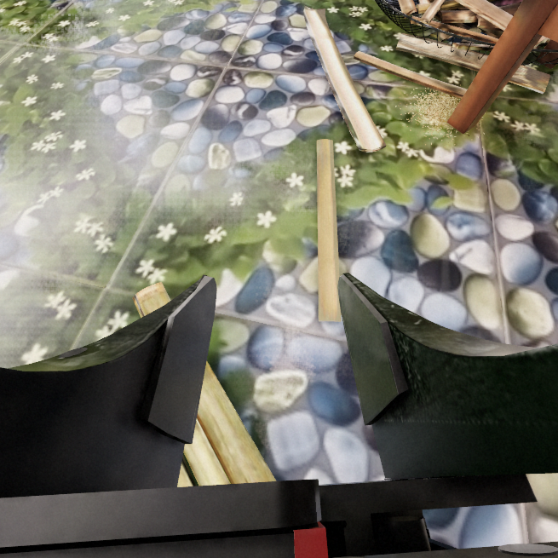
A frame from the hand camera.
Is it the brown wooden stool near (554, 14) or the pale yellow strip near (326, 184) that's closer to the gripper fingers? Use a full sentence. The jaws are nearer to one of the brown wooden stool near (554, 14) and the pale yellow strip near (326, 184), namely the pale yellow strip.
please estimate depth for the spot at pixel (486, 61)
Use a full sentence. From where the picture was taken, the spot at pixel (486, 61) is about 331 mm away.
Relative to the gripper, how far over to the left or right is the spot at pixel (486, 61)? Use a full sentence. I need to move sideways to line up with the spot at pixel (486, 61), and the move is 242 mm right.
